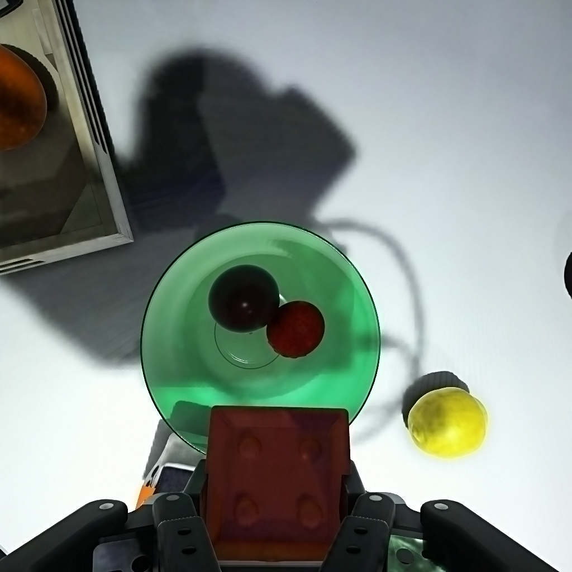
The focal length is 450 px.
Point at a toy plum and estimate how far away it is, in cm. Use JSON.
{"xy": [241, 292], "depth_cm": 30.3}
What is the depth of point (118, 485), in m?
0.345
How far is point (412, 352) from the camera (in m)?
0.380
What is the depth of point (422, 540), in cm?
12.9
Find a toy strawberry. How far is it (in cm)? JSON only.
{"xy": [305, 327], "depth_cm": 31.6}
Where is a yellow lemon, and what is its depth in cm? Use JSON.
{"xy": [456, 418], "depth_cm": 33.0}
